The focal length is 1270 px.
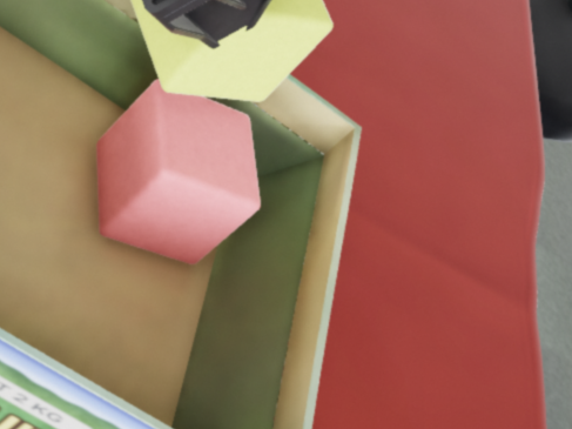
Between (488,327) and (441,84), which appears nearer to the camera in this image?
(488,327)

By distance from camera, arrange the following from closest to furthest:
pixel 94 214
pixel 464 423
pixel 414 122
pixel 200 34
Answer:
pixel 200 34
pixel 94 214
pixel 464 423
pixel 414 122

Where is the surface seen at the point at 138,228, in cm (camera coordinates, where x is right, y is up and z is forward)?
(-7.4, -0.7, 63.8)

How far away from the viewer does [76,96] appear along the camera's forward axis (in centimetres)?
68.5

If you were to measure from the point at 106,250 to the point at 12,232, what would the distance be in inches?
2.09

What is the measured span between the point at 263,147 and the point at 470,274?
0.20 metres

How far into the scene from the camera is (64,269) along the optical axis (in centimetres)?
61.4

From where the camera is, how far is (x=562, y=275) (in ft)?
8.07

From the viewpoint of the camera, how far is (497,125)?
98.1 centimetres

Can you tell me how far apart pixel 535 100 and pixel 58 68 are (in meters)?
0.48

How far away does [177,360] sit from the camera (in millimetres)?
630

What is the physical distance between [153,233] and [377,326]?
175 mm

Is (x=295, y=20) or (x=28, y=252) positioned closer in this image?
(x=295, y=20)

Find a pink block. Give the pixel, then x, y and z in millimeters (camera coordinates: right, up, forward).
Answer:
(165,148), at (-58, 32, 613)

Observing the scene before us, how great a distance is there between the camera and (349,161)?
2.264ft

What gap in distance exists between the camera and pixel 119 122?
0.66 m

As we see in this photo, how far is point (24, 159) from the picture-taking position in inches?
25.03

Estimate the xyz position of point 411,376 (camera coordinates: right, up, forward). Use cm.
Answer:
(7.4, -9.5, 75.0)
